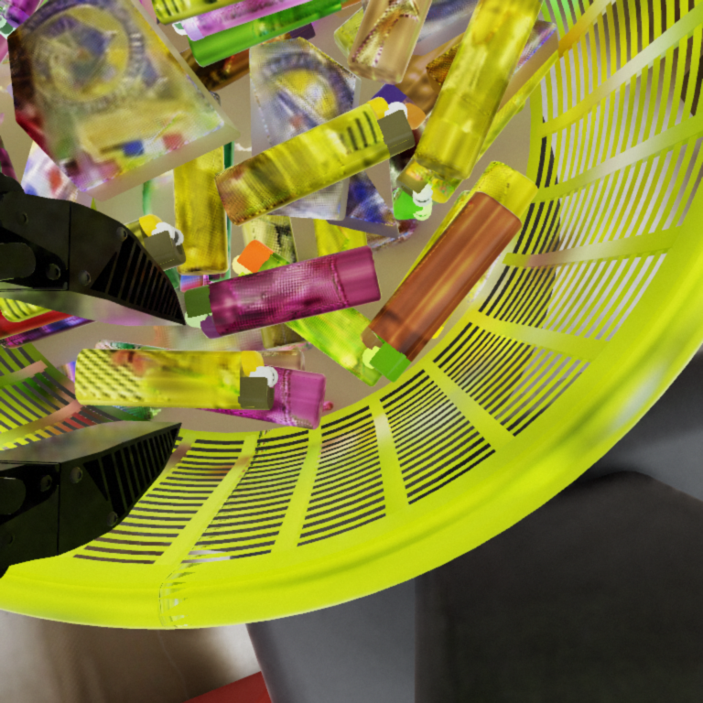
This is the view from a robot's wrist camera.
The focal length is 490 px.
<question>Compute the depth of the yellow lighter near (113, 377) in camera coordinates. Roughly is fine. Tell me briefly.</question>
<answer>About 0.18 m.</answer>
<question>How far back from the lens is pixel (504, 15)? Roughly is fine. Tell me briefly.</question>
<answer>Depth: 0.17 m.</answer>
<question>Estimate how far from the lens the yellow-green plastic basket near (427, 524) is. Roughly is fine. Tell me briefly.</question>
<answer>Estimated at 0.12 m.</answer>
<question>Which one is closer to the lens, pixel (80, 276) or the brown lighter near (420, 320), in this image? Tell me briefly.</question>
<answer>Pixel (80, 276) is closer.</answer>
